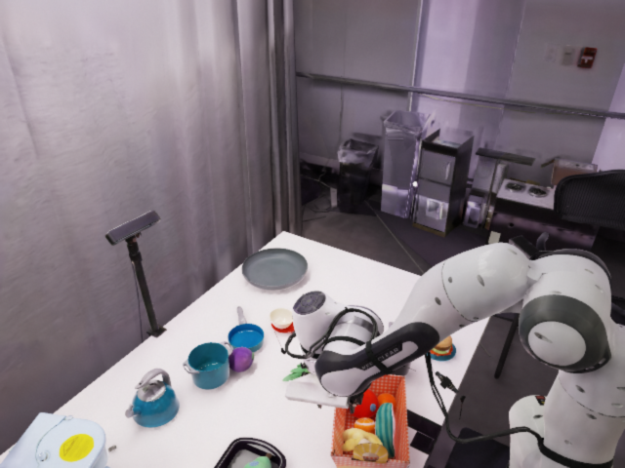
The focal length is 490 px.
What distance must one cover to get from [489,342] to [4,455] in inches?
87.75

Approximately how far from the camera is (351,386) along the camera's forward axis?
2.858ft

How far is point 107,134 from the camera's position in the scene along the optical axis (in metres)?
1.777

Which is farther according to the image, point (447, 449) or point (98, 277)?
point (447, 449)

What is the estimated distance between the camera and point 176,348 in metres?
1.538

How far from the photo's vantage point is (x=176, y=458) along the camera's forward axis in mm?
1219

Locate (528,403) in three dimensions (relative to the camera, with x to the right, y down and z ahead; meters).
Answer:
(0.399, 0.313, 0.910)

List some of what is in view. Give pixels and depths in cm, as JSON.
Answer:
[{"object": "teal pot", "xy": [210, 369], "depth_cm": 146.5}, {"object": "teal kettle", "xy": [149, 412], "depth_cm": 127.5}, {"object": "large dark grey plate", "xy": [278, 262], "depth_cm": 192.8}]

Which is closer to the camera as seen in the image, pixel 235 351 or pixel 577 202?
pixel 235 351

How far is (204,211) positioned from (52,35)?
1109 mm

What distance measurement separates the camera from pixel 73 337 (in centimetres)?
190.8

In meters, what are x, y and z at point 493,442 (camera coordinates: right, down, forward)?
(0.483, 0.555, 1.313)

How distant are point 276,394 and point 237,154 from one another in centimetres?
154.0

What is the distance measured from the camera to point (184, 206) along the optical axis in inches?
90.91

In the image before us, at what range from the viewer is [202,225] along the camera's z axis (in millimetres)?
2449

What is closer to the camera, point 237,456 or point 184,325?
point 237,456

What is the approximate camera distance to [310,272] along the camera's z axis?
1884 mm

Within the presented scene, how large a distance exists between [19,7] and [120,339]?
1.307 meters
